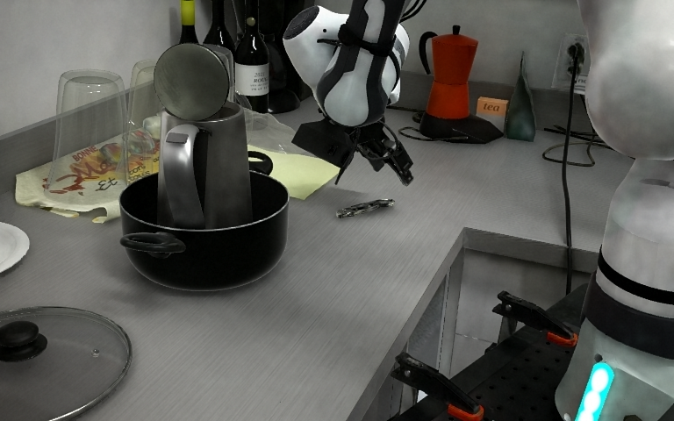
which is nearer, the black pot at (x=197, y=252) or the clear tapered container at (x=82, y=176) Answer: black pot
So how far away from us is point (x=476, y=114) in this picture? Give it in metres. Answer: 1.81
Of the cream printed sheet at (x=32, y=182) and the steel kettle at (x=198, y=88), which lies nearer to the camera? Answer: steel kettle
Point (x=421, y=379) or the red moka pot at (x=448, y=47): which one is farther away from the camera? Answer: red moka pot at (x=448, y=47)
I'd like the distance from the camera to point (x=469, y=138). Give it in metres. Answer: 1.70
